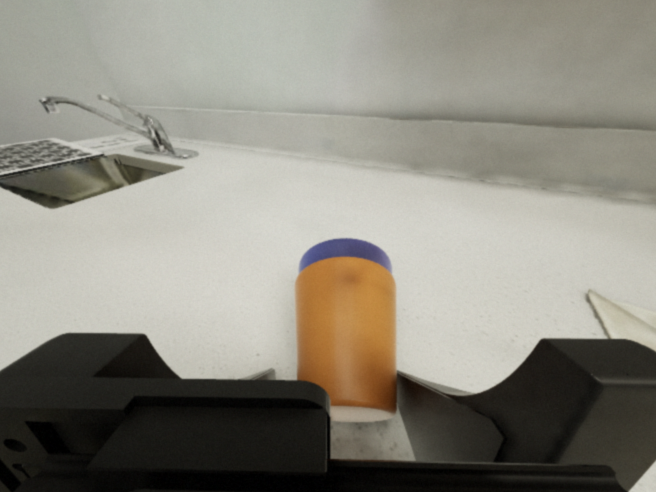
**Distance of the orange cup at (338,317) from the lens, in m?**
0.126 metres

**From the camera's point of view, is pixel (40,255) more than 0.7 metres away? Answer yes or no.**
no

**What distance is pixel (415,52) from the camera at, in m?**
0.434 metres

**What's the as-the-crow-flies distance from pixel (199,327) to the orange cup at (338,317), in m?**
0.139 metres

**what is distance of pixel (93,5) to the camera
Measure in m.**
0.711 metres

